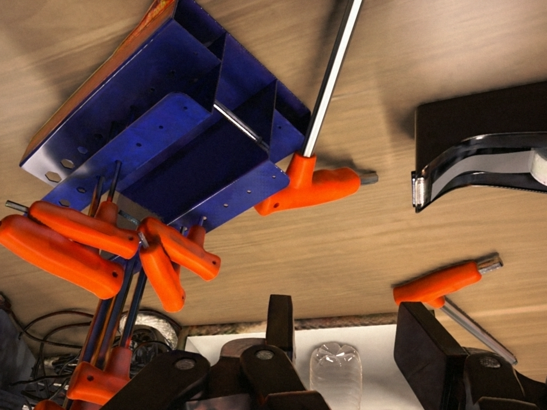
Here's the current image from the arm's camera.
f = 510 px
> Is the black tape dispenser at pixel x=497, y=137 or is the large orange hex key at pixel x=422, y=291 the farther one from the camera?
That's the large orange hex key.
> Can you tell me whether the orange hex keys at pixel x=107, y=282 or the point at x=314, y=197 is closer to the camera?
The orange hex keys at pixel x=107, y=282 is nearer the lens.
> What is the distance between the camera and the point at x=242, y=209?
Maybe 33.3 centimetres.
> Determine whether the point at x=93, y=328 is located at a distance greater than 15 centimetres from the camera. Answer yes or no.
Yes.
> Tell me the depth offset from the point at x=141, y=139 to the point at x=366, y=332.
The point at x=366, y=332 is 30.2 centimetres farther back.
